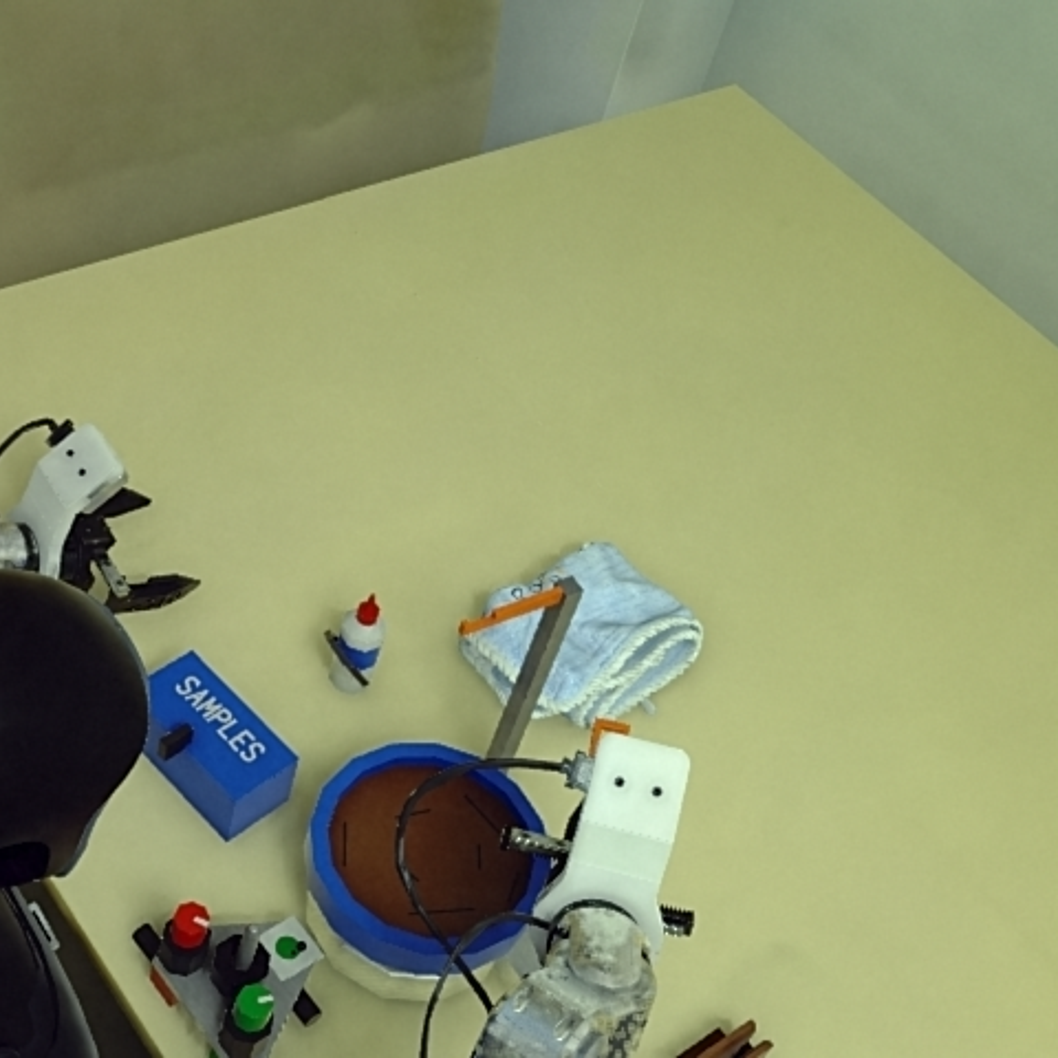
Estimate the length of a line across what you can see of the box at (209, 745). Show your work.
True size ≈ 7.7 cm
Endpoints: (171, 784), (248, 706)
Apparent size = sqrt((248 - 171)^2 + (784 - 706)^2) = 110 px
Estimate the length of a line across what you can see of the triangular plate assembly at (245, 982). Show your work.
True size ≈ 9.5 cm
Endpoints: (161, 937), (293, 1009)
Apparent size = sqrt((293 - 161)^2 + (1009 - 937)^2) = 150 px
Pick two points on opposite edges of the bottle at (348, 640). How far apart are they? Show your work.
True size ≈ 4.4 cm
Endpoints: (324, 633), (381, 649)
Apparent size = sqrt((381 - 324)^2 + (649 - 633)^2) = 59 px
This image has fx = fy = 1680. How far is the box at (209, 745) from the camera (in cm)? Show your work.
Distance from the camera = focal length * true size / apparent size = 1680 * 7.7 / 110 = 117.6 cm
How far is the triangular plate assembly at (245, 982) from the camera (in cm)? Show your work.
Distance from the camera = focal length * true size / apparent size = 1680 * 9.5 / 150 = 106.4 cm
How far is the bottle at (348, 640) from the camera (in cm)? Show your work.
Distance from the camera = focal length * true size / apparent size = 1680 * 4.4 / 59 = 125.3 cm
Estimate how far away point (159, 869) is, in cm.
113.5
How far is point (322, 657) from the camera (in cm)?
128.5
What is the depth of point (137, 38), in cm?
192.6
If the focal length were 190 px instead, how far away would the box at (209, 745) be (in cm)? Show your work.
Distance from the camera = focal length * true size / apparent size = 190 * 7.7 / 110 = 13.3 cm
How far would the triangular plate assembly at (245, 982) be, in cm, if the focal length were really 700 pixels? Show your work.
Distance from the camera = focal length * true size / apparent size = 700 * 9.5 / 150 = 44.3 cm
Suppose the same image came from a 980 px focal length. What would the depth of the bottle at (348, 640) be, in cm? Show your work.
Distance from the camera = focal length * true size / apparent size = 980 * 4.4 / 59 = 73.1 cm
